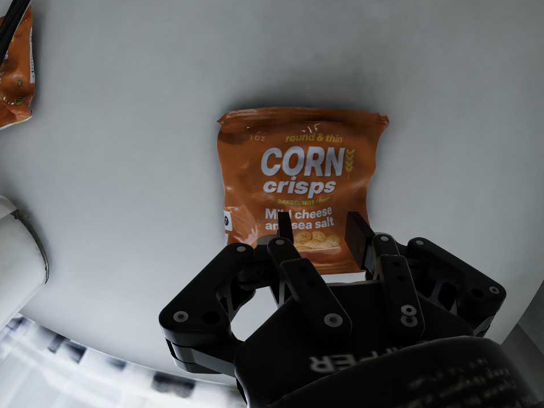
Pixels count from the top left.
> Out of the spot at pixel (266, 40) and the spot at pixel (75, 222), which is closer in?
spot at pixel (266, 40)
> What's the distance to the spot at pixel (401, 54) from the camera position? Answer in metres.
0.193
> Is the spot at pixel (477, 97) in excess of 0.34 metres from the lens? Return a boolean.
false
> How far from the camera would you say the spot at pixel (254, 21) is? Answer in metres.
0.185
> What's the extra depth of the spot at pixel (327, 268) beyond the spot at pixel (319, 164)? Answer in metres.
0.043
